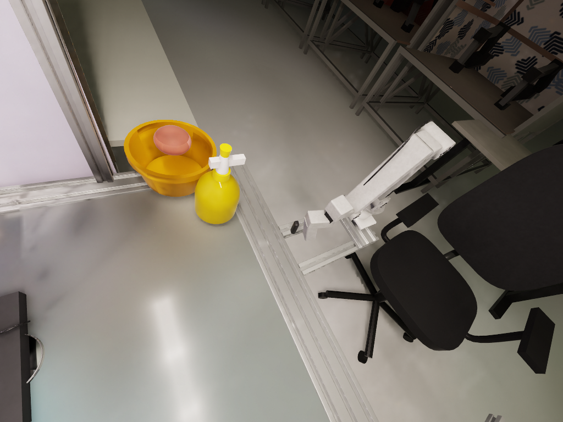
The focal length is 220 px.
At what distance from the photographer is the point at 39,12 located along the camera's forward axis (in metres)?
0.257

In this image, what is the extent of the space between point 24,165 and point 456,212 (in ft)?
4.744

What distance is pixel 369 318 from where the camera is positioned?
136.8 centimetres

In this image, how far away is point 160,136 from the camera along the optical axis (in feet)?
1.484

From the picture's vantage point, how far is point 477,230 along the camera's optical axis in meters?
1.009

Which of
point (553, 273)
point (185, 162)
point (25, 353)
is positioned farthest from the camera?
point (553, 273)

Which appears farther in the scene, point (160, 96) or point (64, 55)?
point (160, 96)

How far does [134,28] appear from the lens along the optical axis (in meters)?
0.854

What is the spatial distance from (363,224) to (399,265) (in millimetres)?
574

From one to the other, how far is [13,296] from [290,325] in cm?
46.0

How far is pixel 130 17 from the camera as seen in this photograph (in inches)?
34.87

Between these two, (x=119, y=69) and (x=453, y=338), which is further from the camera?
(x=453, y=338)

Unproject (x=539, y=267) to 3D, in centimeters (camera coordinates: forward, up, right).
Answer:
(89.7, -22.8, 103.2)

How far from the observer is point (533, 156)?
0.837m

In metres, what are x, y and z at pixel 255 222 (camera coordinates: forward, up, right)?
(0.573, -0.030, -0.065)

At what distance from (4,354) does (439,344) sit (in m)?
1.200

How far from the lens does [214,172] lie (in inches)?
17.07
